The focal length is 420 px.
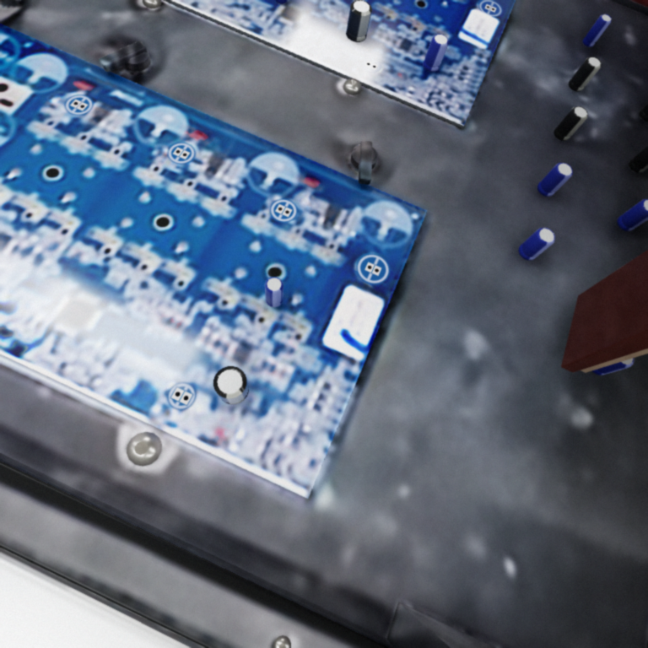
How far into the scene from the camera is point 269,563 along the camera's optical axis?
100 mm

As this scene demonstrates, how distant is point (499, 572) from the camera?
0.344ft

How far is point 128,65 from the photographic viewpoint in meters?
0.142

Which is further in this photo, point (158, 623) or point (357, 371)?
point (357, 371)

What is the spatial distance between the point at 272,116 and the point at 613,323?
0.121m

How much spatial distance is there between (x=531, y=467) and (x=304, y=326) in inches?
2.90

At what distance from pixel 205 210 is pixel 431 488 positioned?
0.337ft

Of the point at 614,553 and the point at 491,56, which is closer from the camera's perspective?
the point at 614,553

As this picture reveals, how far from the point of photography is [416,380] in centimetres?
11.9

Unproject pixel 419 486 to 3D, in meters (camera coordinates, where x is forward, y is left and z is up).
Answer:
(0.109, -0.025, -0.043)

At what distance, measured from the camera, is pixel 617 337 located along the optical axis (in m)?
0.093

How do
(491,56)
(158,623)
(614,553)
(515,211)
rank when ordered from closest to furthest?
(158,623) < (614,553) < (515,211) < (491,56)

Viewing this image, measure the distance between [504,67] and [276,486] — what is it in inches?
6.95

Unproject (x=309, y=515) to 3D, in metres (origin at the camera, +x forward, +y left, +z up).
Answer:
(0.104, 0.004, -0.048)

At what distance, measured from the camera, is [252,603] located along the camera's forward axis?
9.2 cm

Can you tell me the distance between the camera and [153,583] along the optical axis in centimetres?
9.1

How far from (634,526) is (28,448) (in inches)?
6.23

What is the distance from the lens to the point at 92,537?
0.303 feet

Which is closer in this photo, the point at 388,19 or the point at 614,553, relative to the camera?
the point at 614,553

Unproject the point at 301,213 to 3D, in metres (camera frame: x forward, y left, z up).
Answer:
(0.131, 0.007, 0.035)

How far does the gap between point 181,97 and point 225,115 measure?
0.64 inches

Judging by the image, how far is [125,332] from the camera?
11.2 cm

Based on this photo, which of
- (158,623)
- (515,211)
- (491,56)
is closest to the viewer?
(158,623)
